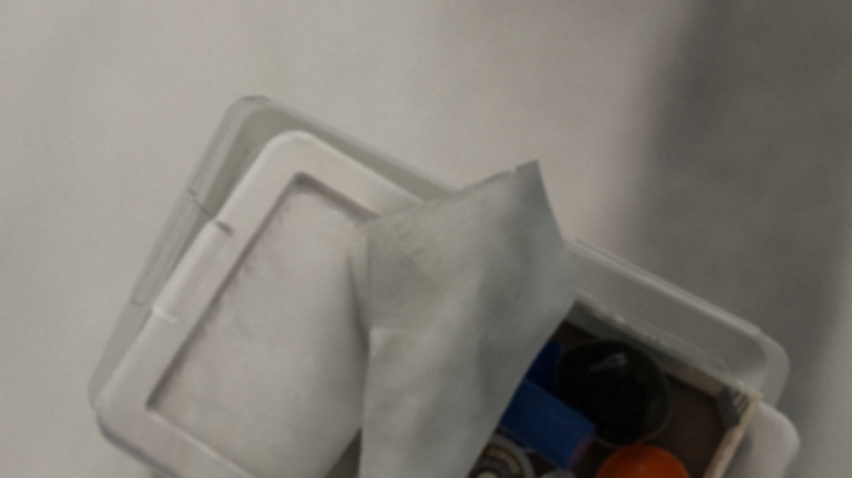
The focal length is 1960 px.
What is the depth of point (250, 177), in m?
1.08
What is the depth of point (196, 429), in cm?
104.8
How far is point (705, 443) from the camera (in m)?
1.04
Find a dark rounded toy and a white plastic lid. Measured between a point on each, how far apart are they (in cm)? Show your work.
Dark rounded toy: pixel (628, 400), depth ≈ 99.5 cm
White plastic lid: pixel (283, 360), depth ≈ 105.9 cm
Offset in the image plane ≈ 17.7 cm
Depth offset = 105.9 − 99.5 = 6.4 cm
Distance = √(offset in the image plane² + depth offset²) = √(17.7² + 6.4²) = 18.8 cm
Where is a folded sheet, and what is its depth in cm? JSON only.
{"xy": [429, 366], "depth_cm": 100.0}
